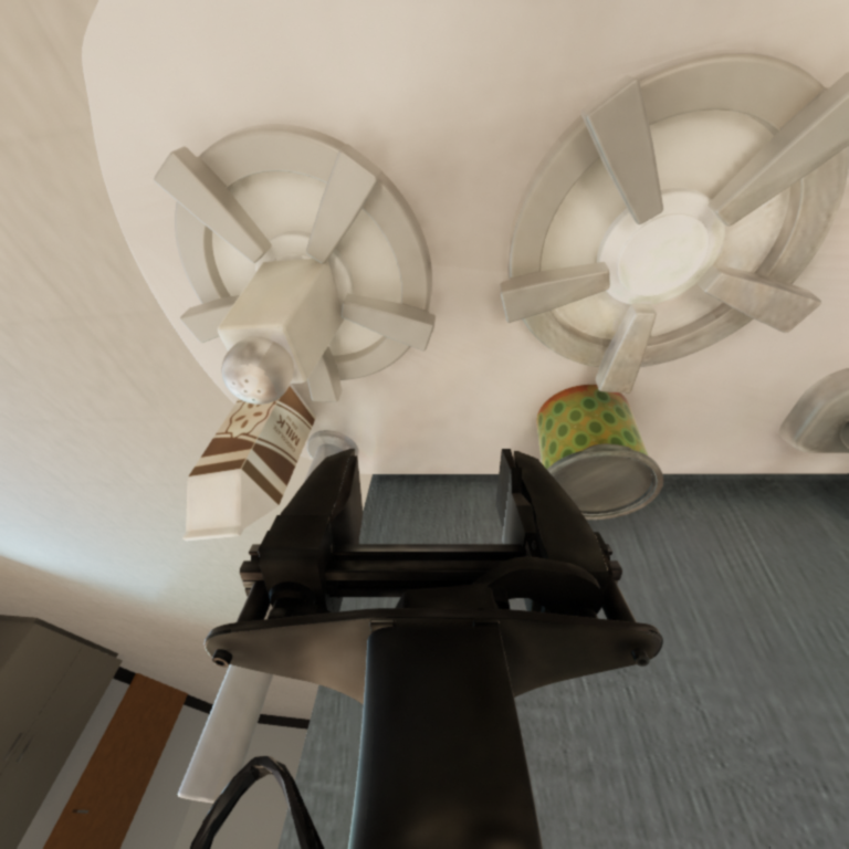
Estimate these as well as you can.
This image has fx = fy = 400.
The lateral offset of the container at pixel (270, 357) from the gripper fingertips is six centimetres left.
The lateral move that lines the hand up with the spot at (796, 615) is twenty-one centimetres right.
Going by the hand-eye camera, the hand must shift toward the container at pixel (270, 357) up.
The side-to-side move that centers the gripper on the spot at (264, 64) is six centimetres left.
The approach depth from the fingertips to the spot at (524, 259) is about eight centimetres.
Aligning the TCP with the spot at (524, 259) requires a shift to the right.
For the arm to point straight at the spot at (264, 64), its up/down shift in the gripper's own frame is fourteen centimetres up.
